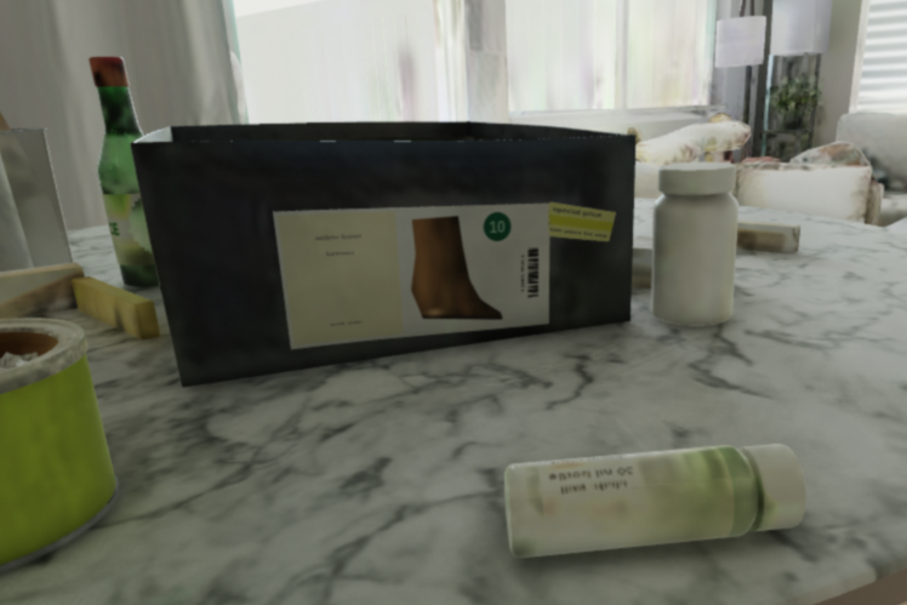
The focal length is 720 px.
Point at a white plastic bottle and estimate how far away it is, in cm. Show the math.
Location: (690, 297)
Edges: (693, 325), (695, 195)
Apparent size = √((695 − 693)² + (325 − 195)²) = 130 px
Physical size ≈ 7.9 cm
Distance from the camera = focal length × physical size ÷ apparent size = 720 × 7.9 ÷ 130 = 43.8 cm
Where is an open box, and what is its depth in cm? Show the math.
Location: (284, 269)
Edges: (154, 260), (634, 189)
Apparent size = √((634 − 154)² + (260 − 189)²) = 485 px
Physical size ≈ 26.6 cm
Distance from the camera = focal length × physical size ÷ apparent size = 720 × 26.6 ÷ 485 = 39.5 cm
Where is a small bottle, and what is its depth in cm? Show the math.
Location: (732, 494)
Edges: (505, 511), (804, 484)
Apparent size = √((804 − 505)² + (511 − 484)²) = 300 px
Physical size ≈ 9.2 cm
Distance from the camera = focal length × physical size ÷ apparent size = 720 × 9.2 ÷ 300 = 22.1 cm
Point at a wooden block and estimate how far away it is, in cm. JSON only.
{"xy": [12, 286], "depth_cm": 50.3}
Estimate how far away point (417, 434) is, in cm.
31.0
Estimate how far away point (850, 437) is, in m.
0.30
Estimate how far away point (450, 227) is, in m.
0.40
